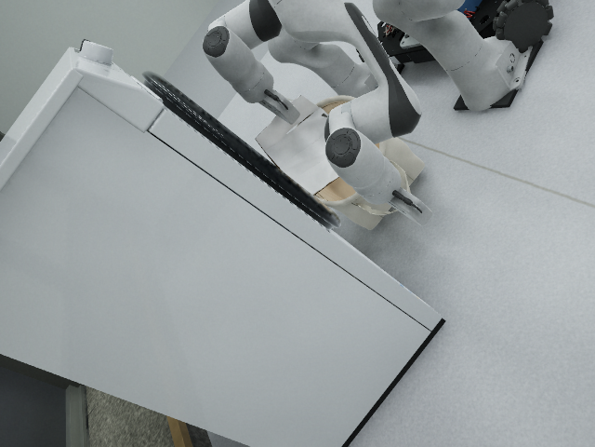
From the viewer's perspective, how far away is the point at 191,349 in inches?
32.70

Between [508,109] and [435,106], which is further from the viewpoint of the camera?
[435,106]

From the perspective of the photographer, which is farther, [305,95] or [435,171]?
[305,95]

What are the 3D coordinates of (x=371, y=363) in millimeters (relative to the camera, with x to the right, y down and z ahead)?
(147, 279, 1006)

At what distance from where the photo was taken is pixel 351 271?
904 mm

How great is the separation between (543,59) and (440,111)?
289mm

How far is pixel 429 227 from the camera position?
4.029 ft

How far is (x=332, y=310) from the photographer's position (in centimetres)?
92.0

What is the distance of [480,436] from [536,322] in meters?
0.226

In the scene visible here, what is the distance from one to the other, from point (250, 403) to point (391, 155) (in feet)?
2.101

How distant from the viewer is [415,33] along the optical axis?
1.197 metres

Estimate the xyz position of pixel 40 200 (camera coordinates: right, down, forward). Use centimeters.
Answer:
(-33.7, -3.0, 66.1)

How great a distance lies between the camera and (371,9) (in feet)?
6.977

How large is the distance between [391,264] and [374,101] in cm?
47.6

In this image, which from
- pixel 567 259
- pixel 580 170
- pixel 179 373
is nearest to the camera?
pixel 179 373

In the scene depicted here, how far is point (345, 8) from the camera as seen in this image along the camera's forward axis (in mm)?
893

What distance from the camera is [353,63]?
1.636m
